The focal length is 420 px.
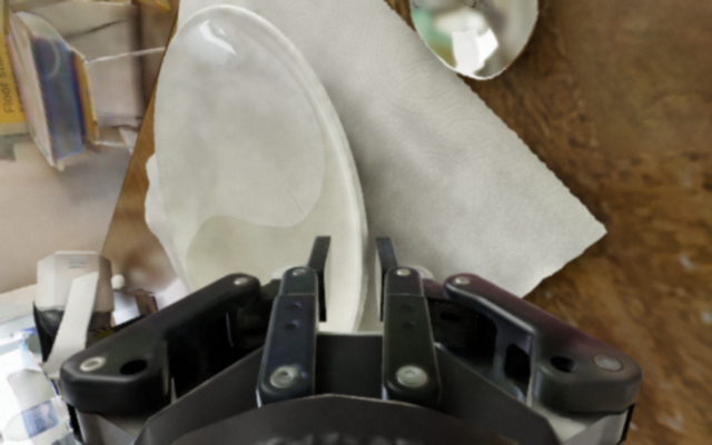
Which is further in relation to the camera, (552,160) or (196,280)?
(196,280)

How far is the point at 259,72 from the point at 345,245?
10.6cm

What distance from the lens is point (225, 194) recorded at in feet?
0.990

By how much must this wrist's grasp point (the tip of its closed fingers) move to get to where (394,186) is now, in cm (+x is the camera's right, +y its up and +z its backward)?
(1.9, 3.2, -0.6)

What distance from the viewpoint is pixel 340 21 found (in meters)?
0.193

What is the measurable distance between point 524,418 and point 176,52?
27.0 cm

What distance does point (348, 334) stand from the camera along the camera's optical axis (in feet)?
0.371

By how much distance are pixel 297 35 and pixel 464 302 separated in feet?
0.529

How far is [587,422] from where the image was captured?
0.300 feet

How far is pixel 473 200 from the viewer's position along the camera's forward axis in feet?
0.533

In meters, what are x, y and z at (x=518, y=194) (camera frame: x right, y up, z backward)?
(0.058, 0.010, -0.151)

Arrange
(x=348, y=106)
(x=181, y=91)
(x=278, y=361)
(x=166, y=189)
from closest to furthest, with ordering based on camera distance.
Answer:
1. (x=278, y=361)
2. (x=348, y=106)
3. (x=181, y=91)
4. (x=166, y=189)

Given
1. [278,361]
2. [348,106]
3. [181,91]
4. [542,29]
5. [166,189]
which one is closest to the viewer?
[278,361]

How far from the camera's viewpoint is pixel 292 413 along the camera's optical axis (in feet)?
0.164

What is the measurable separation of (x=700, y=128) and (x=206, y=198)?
0.290m

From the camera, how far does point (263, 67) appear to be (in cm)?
22.6

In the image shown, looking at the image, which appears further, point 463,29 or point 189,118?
point 189,118

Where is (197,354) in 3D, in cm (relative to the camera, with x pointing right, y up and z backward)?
(-4.5, -3.7, -11.9)

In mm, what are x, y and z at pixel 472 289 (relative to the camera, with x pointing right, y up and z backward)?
(36, -21, -130)

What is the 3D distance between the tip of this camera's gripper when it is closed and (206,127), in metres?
0.168

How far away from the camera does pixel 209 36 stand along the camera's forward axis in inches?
9.34

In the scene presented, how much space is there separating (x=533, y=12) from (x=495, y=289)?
0.268ft

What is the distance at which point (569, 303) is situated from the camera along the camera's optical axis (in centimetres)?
15.6

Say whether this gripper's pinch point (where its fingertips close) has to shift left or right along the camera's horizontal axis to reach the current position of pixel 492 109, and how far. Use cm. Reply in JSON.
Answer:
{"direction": "right", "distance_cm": 5.3}

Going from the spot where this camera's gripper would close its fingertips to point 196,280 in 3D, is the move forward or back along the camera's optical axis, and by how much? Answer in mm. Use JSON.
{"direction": "forward", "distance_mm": 139}

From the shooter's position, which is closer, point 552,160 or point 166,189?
point 552,160

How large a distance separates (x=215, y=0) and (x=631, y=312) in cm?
27.2
